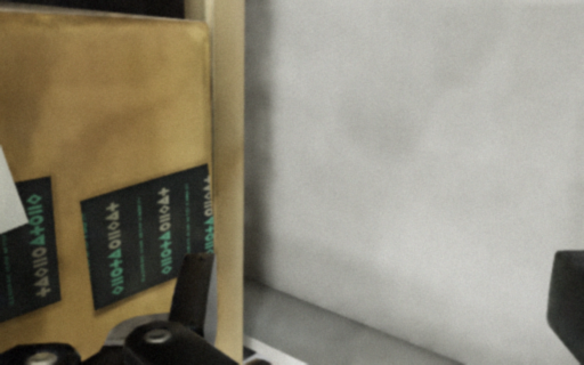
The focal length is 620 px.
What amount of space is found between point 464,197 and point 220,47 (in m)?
0.225

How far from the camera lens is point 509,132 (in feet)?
1.517

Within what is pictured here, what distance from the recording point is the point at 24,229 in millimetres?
300

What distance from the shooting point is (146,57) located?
0.333 m

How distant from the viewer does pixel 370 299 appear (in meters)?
0.577

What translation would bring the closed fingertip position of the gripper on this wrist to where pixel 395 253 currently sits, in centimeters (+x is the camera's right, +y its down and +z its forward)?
(6.8, 4.0, 37.9)

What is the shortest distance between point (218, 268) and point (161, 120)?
162 mm

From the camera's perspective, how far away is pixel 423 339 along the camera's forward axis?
54.8 centimetres

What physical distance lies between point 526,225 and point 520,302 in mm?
63

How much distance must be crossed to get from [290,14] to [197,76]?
0.233 meters

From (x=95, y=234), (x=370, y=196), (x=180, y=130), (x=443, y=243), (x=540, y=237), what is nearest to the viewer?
(x=95, y=234)

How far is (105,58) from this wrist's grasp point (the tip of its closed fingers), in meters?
0.204

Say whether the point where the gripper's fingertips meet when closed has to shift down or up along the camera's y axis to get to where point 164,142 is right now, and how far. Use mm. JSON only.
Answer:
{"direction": "up", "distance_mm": 46}

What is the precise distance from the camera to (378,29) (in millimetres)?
515

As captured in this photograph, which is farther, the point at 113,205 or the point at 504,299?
the point at 504,299

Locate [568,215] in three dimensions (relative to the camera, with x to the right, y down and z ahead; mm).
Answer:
(199, 23, 447)

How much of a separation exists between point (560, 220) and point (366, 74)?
0.195 metres

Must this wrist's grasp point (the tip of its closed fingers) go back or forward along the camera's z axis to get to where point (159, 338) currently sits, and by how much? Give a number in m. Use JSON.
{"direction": "back", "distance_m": 0.063}

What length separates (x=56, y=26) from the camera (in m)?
0.289

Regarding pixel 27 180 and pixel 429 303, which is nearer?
pixel 27 180

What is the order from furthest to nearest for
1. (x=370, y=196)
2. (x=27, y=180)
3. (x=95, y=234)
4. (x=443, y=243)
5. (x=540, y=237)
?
(x=370, y=196)
(x=443, y=243)
(x=540, y=237)
(x=95, y=234)
(x=27, y=180)

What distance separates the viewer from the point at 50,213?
1.013 feet

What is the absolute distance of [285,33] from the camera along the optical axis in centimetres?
57.8

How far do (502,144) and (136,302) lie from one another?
0.944ft

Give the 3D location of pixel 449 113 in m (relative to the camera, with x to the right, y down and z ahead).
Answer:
(0.124, -0.054, 0.490)

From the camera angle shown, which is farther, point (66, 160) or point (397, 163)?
point (397, 163)

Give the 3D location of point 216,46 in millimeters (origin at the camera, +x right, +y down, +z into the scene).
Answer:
(-52, -94, 428)
